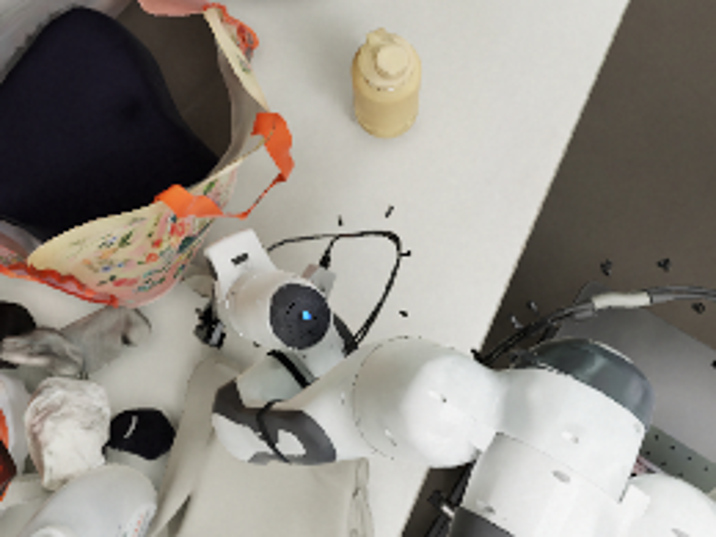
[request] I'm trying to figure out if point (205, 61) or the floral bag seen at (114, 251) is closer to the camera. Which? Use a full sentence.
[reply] Measured from the camera, the closer of point (205, 61) and the floral bag seen at (114, 251) is the floral bag seen at (114, 251).
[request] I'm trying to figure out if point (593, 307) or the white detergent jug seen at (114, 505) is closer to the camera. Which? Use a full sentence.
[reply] Measured from the camera, the closer of point (593, 307) and the white detergent jug seen at (114, 505) is point (593, 307).
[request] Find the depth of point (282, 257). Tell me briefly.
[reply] Looking through the camera, point (282, 257) is about 140 centimetres away.
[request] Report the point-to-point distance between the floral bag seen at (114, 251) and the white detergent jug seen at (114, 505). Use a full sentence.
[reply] The straight-line distance between the floral bag seen at (114, 251) and the white detergent jug seen at (114, 505) is 30 centimetres.
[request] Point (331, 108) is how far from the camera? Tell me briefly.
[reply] The distance from the camera to point (331, 108) is 142 centimetres.
